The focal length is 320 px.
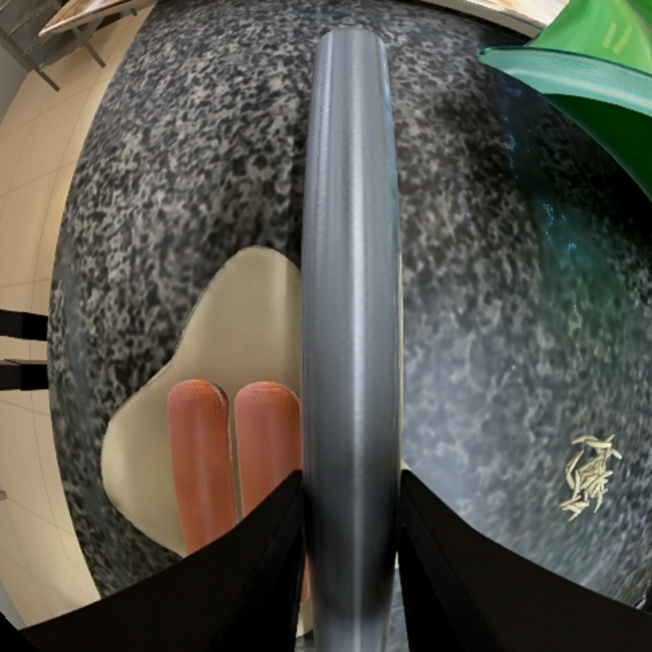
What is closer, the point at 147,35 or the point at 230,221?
the point at 230,221

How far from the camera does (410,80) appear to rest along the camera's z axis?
0.428 feet

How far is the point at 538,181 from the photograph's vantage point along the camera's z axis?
0.397 ft

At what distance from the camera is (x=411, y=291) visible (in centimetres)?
12.3

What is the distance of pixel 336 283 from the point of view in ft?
0.206

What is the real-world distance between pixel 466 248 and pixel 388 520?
107 mm

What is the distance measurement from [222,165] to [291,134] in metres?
0.036

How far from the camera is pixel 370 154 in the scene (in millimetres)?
64

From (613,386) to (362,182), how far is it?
15.4cm

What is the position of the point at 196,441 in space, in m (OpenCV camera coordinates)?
(-0.046, 0.041, 0.103)

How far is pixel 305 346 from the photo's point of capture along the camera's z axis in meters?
0.067

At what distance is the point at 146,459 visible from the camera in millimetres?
123

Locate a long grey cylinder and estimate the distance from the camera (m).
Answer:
(350, 139), 0.064 m

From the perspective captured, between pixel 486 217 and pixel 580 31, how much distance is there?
0.366ft

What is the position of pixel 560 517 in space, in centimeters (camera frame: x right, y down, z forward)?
(11.2, 9.8, 10.8)

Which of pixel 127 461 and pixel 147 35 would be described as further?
pixel 147 35

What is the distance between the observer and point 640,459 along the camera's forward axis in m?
0.105
